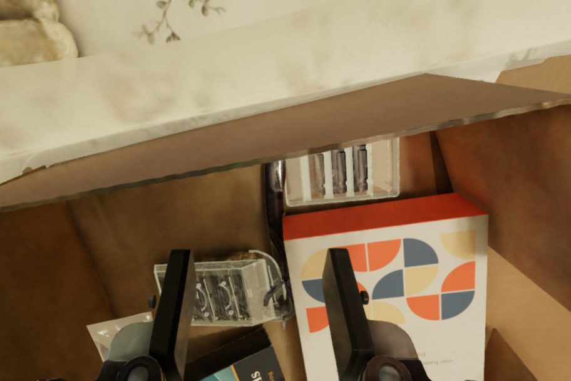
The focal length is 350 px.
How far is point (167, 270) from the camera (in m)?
0.11
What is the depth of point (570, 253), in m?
0.14
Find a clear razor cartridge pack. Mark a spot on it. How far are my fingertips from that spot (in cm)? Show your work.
Where the fingertips would meet: pixel (258, 259), depth ≈ 13.2 cm
Clear razor cartridge pack: pixel (239, 280), depth ≈ 23.7 cm
Ahead = object depth − fingertip depth = 23.7 − 13.2 = 10.5 cm
Right of the fingertips ≈ -1.1 cm
Down from the fingertips ≈ 3.8 cm
Distance = √(ahead² + right² + down²) = √(10.5² + (-1.1)² + 3.8²) = 11.2 cm
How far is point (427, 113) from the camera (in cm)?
13.1
